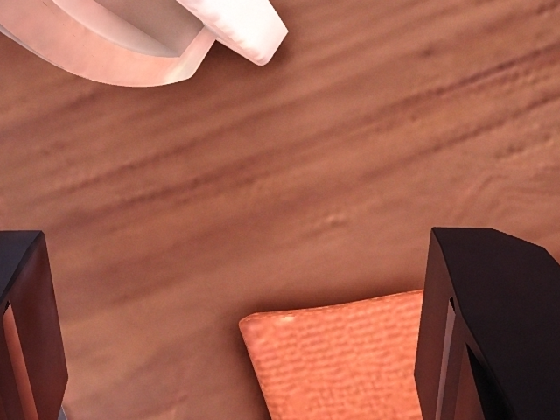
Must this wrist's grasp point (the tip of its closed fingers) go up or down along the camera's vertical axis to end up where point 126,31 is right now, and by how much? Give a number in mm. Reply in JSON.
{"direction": "up", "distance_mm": 43}

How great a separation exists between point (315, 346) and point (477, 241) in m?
0.109

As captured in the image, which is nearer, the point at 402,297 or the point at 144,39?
the point at 144,39

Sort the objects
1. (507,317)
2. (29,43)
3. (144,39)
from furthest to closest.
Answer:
(144,39), (29,43), (507,317)

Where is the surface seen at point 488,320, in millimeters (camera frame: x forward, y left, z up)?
(72, -19, -10)

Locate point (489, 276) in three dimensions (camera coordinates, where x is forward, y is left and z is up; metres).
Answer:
(0.079, -0.021, -0.007)

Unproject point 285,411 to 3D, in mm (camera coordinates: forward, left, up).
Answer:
(191, -1, -49)

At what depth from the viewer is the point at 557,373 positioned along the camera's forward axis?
6.5 centimetres

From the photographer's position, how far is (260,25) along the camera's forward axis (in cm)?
15.7

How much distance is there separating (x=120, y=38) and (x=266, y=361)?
91 mm

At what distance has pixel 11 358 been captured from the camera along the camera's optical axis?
79 millimetres

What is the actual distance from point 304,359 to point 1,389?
0.394ft

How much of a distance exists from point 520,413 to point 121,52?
8.6 centimetres

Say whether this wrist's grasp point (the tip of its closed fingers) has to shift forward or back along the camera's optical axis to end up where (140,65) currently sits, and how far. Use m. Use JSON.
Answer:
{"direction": "forward", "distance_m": 0.040}

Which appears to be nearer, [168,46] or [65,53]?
[65,53]

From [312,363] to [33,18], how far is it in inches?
4.64

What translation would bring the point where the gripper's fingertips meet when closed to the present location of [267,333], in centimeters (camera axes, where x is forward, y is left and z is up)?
(9.7, -0.2, -1.9)

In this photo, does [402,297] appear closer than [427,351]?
No

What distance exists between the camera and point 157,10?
0.503 feet

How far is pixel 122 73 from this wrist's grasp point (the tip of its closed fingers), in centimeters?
5.3

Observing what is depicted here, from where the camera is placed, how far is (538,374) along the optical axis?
65mm

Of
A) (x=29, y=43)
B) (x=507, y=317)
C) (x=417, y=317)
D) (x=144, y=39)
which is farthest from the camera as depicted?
(x=417, y=317)

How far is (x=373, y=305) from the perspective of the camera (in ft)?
0.614

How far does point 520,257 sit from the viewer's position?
0.082 meters

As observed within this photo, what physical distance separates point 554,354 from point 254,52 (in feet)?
0.374

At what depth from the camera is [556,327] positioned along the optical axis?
7.1cm

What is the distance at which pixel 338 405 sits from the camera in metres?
0.189
